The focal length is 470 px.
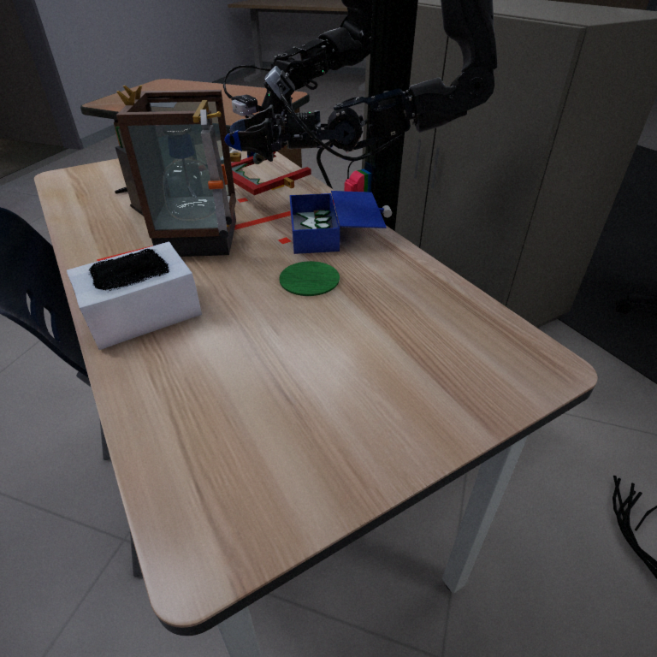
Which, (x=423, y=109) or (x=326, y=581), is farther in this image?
(x=326, y=581)

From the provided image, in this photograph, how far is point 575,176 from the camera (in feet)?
4.545

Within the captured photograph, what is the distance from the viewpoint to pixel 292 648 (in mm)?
1010

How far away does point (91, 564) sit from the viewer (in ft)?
3.763

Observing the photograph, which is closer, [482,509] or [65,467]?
[482,509]

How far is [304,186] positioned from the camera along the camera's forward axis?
44.20 inches

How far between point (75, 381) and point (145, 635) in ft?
2.959

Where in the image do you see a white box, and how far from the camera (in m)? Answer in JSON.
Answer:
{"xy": [157, 302], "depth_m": 0.682}

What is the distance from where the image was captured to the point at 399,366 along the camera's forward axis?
64.6 centimetres

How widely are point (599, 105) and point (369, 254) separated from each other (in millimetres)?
882

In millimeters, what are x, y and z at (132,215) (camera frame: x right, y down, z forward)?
(-421, -243, 1010)

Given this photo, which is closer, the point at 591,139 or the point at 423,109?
the point at 423,109

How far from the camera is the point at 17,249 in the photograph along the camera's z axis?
0.903 meters

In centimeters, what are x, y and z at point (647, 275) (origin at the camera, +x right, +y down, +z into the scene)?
(143.2, -23.6, 211.7)

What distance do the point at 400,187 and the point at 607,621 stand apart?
4.935 feet

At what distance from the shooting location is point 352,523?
18.57 inches

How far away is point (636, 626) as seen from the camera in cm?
104.0

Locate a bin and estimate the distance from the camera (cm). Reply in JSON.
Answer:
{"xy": [314, 239], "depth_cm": 86.5}

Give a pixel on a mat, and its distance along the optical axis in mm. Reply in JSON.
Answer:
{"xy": [313, 279], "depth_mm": 807}

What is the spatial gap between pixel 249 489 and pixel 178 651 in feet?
2.491
